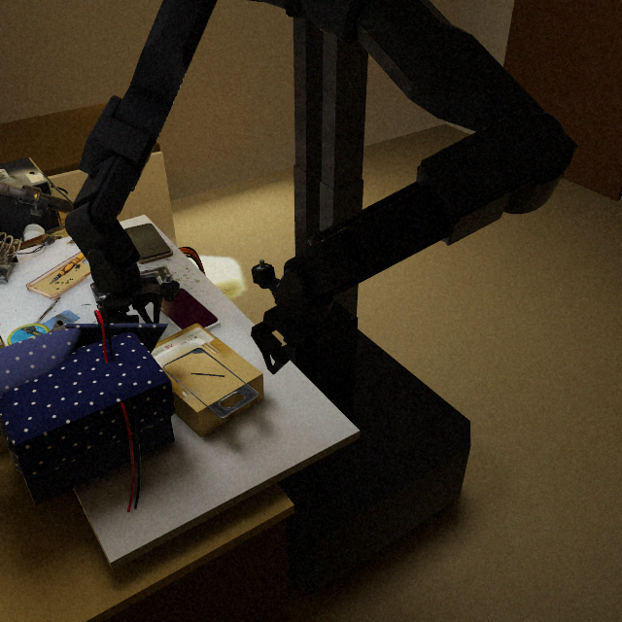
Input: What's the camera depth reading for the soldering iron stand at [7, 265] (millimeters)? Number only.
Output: 1418
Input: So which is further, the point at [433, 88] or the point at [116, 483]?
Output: point at [116, 483]
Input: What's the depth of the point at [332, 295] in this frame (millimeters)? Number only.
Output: 879
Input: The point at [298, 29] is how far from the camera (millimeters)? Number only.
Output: 1193
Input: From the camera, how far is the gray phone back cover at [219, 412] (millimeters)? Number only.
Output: 1016
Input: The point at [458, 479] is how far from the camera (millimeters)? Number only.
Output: 1724
